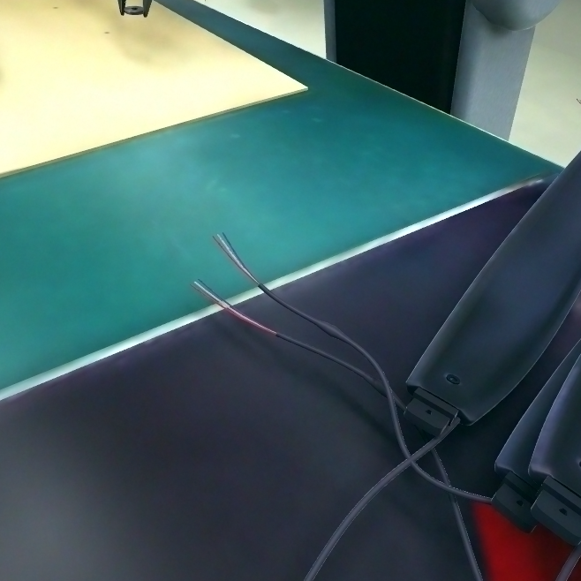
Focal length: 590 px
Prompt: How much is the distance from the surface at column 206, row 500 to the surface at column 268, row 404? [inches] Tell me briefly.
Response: Straight line: 1.7 in.

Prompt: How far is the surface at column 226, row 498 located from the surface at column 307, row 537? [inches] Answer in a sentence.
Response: I'd say 1.2 in.

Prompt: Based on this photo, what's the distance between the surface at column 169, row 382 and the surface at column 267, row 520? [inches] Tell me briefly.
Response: Around 2.6 in, point to point.

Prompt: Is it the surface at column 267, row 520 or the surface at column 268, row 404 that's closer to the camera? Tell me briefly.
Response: The surface at column 267, row 520, I think.

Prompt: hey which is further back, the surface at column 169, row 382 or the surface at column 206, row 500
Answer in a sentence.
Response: The surface at column 169, row 382 is more distant.

